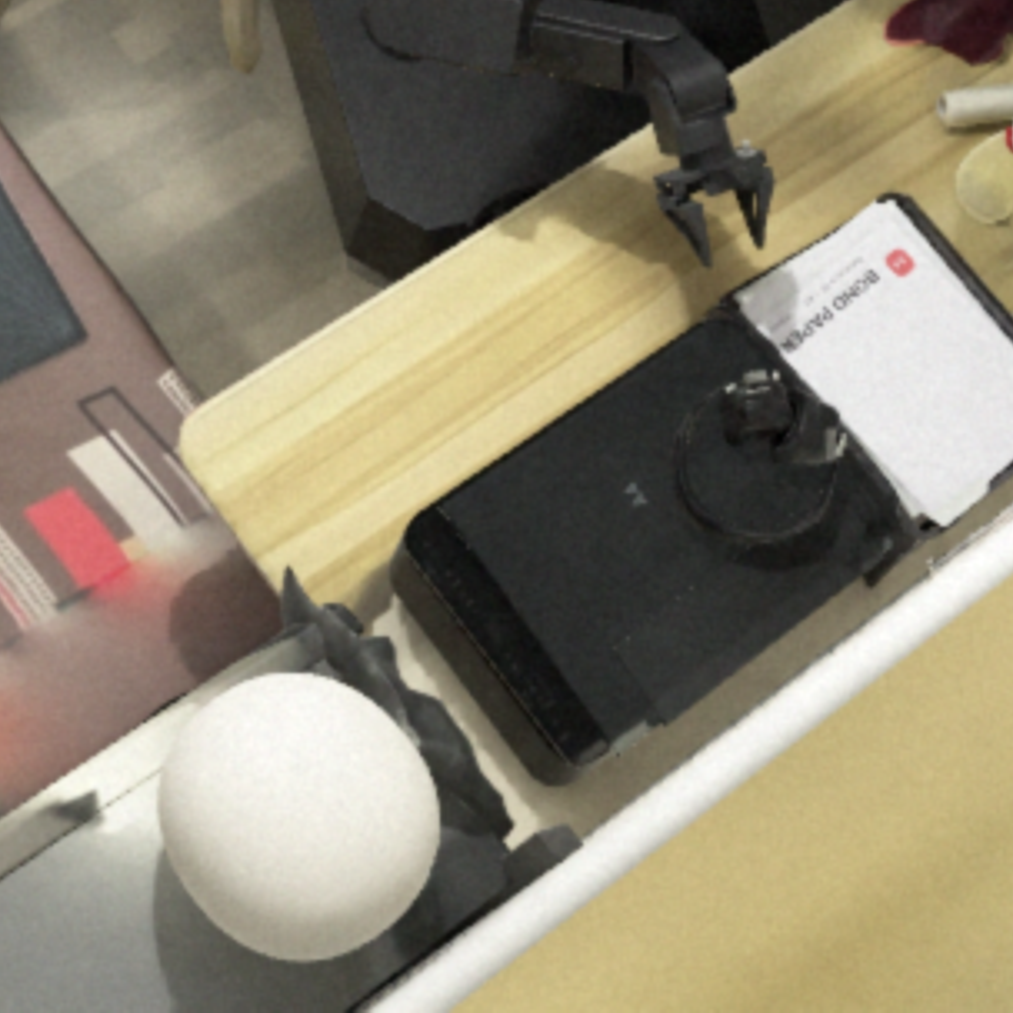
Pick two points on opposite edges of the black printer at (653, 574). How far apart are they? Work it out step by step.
Physical span ≈ 31.8 cm
Opposite edges: (545, 426), (729, 678)
Span in pixels = √((729 - 545)² + (678 - 426)²) = 312 px
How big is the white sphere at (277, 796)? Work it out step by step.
Physical span ≈ 24.6 cm
Opposite edges: (196, 715), (399, 917)
Span in pixels = √((399 - 196)² + (917 - 715)²) = 286 px
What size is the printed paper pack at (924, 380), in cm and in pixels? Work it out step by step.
Physical span ≈ 28.8 cm
Opposite edges: (823, 271), (1005, 466)
Span in pixels = √((1005 - 823)² + (466 - 271)²) = 267 px
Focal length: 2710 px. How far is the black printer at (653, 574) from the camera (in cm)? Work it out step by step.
Depth = focal length × physical span / span in pixels = 2710 × 31.8 / 312 = 276.2 cm
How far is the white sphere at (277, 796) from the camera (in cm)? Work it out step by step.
Depth = focal length × physical span / span in pixels = 2710 × 24.6 / 286 = 233.1 cm
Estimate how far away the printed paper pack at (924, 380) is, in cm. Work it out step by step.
Depth = focal length × physical span / span in pixels = 2710 × 28.8 / 267 = 292.3 cm
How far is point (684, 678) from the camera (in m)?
2.72
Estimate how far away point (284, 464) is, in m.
2.83
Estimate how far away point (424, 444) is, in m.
2.89
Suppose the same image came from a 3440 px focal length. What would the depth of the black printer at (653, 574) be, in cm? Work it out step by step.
Depth = focal length × physical span / span in pixels = 3440 × 31.8 / 312 = 350.6 cm
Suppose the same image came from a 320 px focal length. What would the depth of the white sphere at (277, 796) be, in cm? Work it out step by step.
Depth = focal length × physical span / span in pixels = 320 × 24.6 / 286 = 27.5 cm
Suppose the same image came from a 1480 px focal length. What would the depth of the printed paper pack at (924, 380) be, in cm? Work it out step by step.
Depth = focal length × physical span / span in pixels = 1480 × 28.8 / 267 = 159.6 cm
